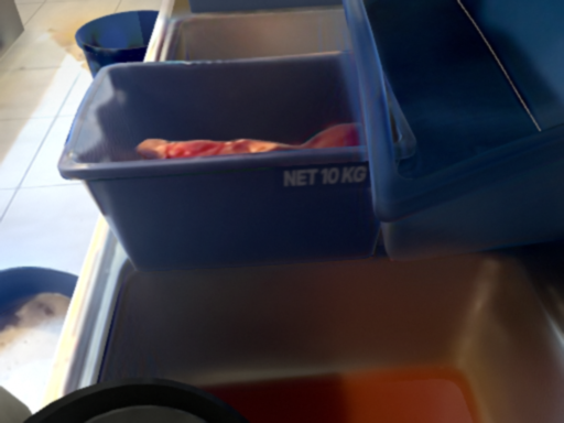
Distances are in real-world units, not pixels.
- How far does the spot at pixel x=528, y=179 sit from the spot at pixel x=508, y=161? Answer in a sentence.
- The distance is about 67 mm.
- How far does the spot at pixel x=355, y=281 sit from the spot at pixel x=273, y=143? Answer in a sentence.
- The distance is about 213 mm.
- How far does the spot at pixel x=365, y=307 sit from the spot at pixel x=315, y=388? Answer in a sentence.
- The distance is about 170 mm.
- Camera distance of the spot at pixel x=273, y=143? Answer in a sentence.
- Its depth is about 703 mm.
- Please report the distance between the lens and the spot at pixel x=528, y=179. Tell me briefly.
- Looks like 423 mm.
